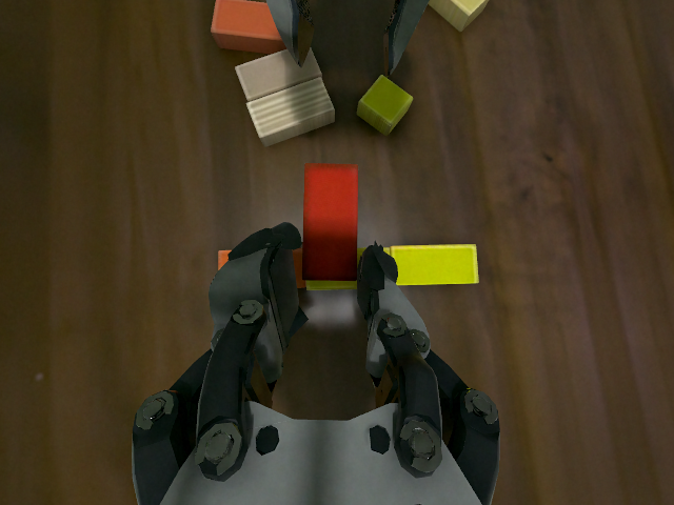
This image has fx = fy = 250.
The z-distance from the camera to the point at (x=72, y=155) is 19 centimeters.
The red block seen at (x=337, y=216) is at a depth of 13 centimeters.
In camera coordinates, the point at (x=249, y=76) has a depth of 18 centimeters.
Seen from the camera, the long yellow block seen at (x=440, y=270) lies at a depth of 17 centimeters.
